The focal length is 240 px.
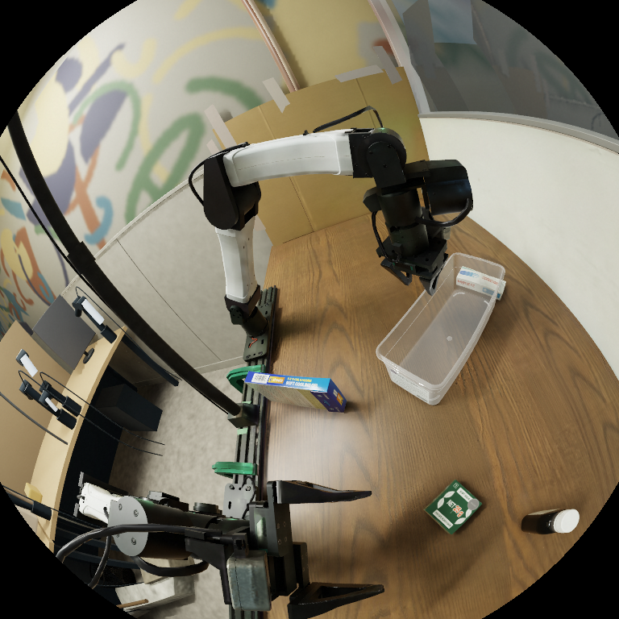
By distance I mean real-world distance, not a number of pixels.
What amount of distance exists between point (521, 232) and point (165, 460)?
2.19m

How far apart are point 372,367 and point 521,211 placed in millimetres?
555

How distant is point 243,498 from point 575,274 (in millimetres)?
797

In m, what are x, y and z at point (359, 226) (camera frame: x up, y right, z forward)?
(0.333, 0.200, 0.933)

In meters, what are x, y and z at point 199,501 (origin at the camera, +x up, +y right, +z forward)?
(-1.116, -0.639, 1.005)

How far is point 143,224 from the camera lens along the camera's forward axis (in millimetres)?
975

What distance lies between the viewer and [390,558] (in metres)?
0.21

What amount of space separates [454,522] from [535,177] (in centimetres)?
67.0

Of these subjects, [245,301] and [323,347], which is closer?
[245,301]

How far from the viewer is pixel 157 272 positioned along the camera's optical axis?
1166 millimetres

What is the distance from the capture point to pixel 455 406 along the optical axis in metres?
0.35

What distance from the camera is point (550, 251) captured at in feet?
1.18

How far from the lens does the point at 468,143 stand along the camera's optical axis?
1.654 feet

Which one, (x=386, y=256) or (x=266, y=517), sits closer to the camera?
(x=266, y=517)

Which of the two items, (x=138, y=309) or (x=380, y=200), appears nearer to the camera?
(x=380, y=200)

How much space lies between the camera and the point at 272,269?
3.076 ft

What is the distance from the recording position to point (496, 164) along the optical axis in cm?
43.7
